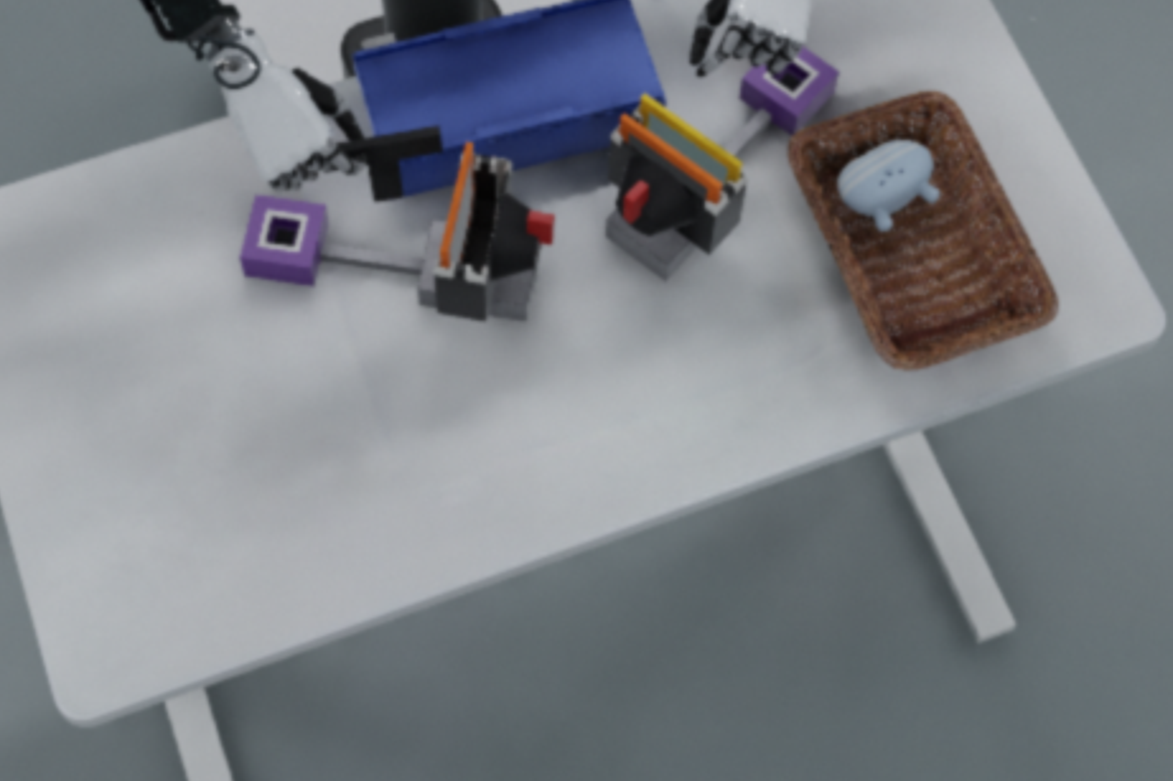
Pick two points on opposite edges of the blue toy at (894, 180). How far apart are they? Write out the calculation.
Physical size: about 10.2 cm
Edge pixels: (850, 207), (931, 158)
Size in pixels = sqrt((931 - 850)^2 + (207 - 158)^2) = 95 px
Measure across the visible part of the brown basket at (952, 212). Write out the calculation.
Physical size: about 20.2 cm
Edge pixels: (837, 267), (1003, 190)
Size in pixels = sqrt((1003 - 837)^2 + (267 - 190)^2) = 183 px
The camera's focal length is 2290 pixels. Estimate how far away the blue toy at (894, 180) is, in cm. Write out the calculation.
Distance from the camera = focal length * physical size / size in pixels = 2290 * 10.2 / 95 = 245.9 cm
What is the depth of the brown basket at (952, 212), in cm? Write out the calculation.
Distance from the camera = focal length * physical size / size in pixels = 2290 * 20.2 / 183 = 252.8 cm
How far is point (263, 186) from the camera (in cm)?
248.6
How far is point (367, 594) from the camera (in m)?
2.263
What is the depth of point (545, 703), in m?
2.999
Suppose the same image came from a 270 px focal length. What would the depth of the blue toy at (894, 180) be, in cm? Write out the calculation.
Distance from the camera = focal length * physical size / size in pixels = 270 * 10.2 / 95 = 29.0 cm
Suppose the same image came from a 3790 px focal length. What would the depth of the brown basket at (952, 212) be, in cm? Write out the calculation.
Distance from the camera = focal length * physical size / size in pixels = 3790 * 20.2 / 183 = 418.3 cm
